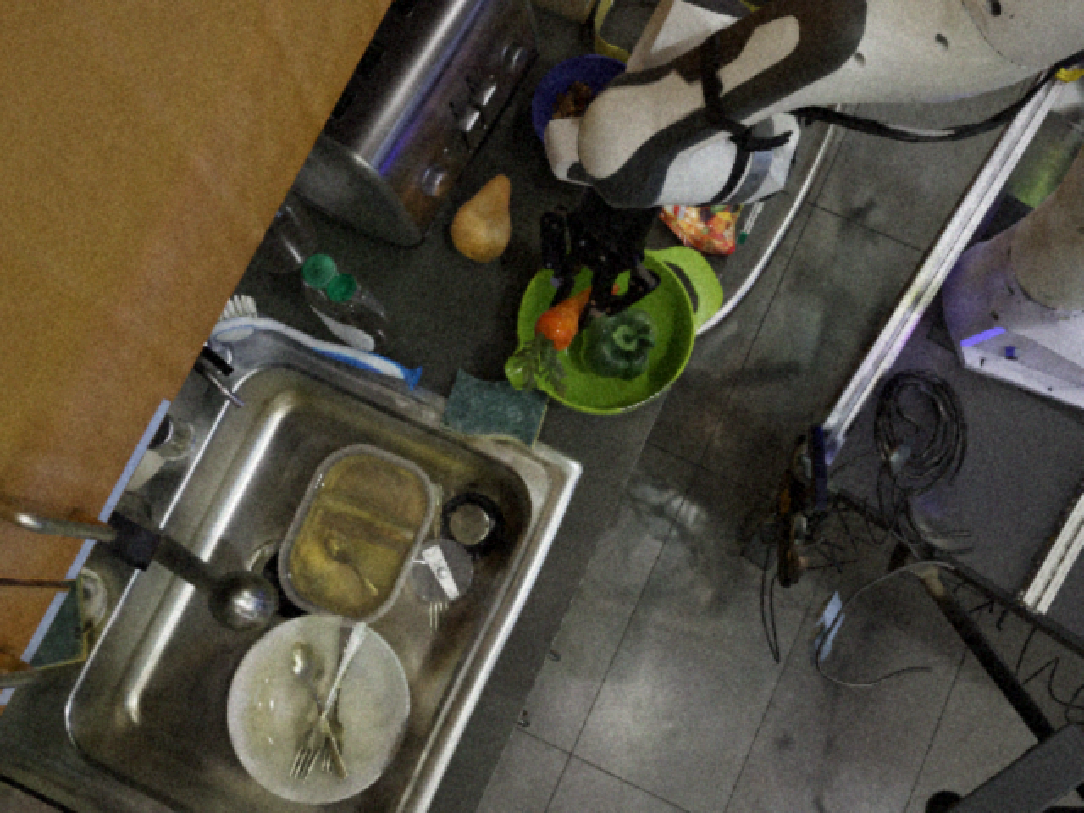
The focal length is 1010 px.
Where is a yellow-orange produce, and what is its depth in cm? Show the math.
Position in the image: (480, 237)
Opposite edges: (480, 189), (480, 262)
Size in the image = 262 - 189 = 73 px
Real size ≈ 8.2 cm
Distance from the camera = focal length × real size / size in the image = 1010 × 8.2 / 73 = 113.5 cm
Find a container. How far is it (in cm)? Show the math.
Position in the image: (342, 563)
Opposite edges: (319, 616), (392, 453)
Size in the image = √((392 - 319)² + (616 - 453)²) = 179 px
Real size ≈ 20.8 cm
Distance from the camera = focal length × real size / size in the image = 1010 × 20.8 / 179 = 117.4 cm
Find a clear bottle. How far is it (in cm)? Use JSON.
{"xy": [365, 312], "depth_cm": 101.9}
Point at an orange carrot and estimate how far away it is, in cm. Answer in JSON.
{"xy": [558, 317], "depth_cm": 100.5}
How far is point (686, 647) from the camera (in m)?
1.924
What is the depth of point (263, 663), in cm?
119.7
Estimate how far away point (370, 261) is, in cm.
117.9
